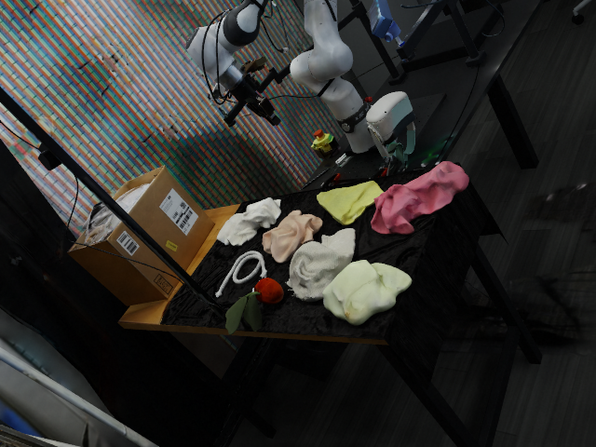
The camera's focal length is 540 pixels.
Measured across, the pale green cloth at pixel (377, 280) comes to 0.18 m.
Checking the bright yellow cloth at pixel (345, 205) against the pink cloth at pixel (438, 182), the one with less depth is the pink cloth.
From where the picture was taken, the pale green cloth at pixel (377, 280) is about 1.25 m away.
